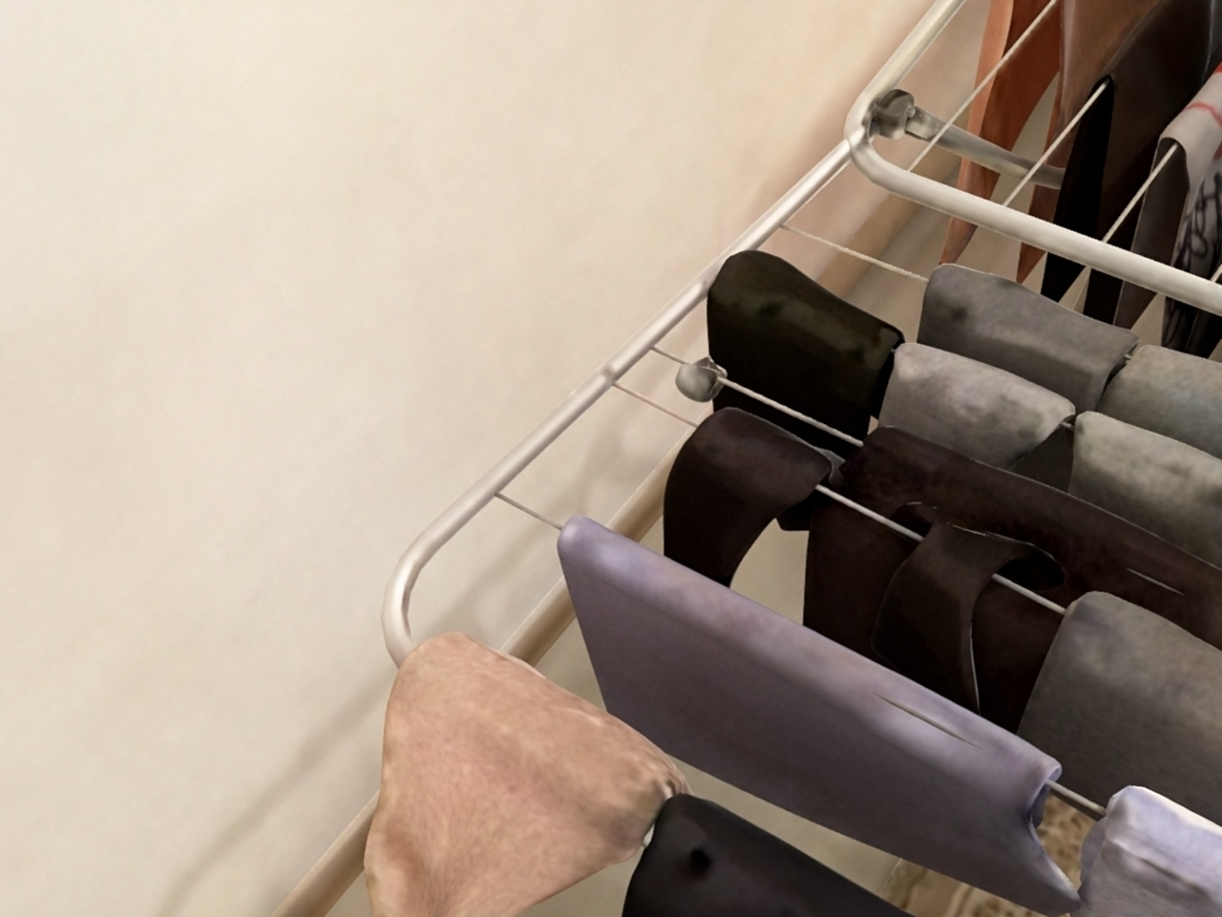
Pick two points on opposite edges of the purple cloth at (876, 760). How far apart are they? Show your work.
Physical size ≈ 24.3 cm
Endpoints: (573, 608), (1041, 843)
Apparent size = √((1041 − 573)² + (843 − 608)²) = 524 px
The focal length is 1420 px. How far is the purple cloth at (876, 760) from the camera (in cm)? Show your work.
Depth = focal length × physical size ÷ apparent size = 1420 × 24.3 ÷ 524 = 65.9 cm
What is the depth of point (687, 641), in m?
0.651
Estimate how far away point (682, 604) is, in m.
0.636
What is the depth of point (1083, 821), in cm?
132.2
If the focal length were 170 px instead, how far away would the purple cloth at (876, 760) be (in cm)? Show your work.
Depth = focal length × physical size ÷ apparent size = 170 × 24.3 ÷ 524 = 7.9 cm
